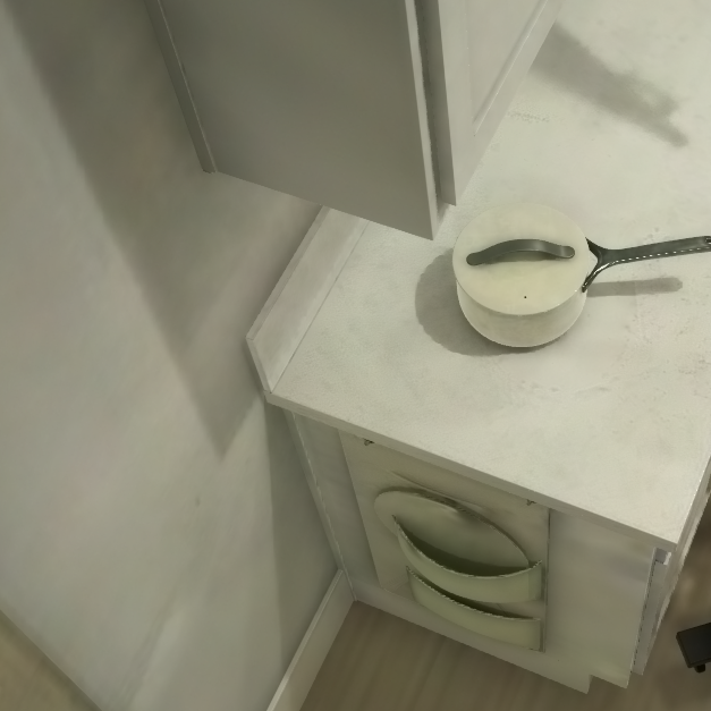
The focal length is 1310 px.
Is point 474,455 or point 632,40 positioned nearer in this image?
point 474,455

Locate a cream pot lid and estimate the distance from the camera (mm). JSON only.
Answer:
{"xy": [547, 250], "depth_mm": 1897}

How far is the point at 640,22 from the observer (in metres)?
2.290

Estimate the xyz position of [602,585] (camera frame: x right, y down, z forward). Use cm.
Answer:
(40.2, 37.5, 211.6)

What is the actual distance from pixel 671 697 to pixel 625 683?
7.81 inches

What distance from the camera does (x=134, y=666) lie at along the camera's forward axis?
74.33 inches

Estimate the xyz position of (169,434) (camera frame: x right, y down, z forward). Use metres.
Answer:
(-0.245, 0.105, 1.747)

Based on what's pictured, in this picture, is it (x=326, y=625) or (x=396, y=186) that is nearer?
(x=396, y=186)

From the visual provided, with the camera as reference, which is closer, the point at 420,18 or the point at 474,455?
the point at 420,18

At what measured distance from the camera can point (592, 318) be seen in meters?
1.990

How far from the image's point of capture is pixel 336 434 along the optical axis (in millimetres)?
2089

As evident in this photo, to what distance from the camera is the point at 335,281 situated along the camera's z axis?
2.080 metres

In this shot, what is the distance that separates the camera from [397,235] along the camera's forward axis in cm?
211.4

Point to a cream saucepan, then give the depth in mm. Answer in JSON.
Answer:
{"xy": [543, 321], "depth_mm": 1900}

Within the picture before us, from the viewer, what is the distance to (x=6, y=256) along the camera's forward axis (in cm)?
128.7

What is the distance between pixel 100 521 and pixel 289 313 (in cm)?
46.3

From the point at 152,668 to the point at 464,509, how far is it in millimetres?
542

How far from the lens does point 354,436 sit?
2.051 m

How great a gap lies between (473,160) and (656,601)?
1.007 m
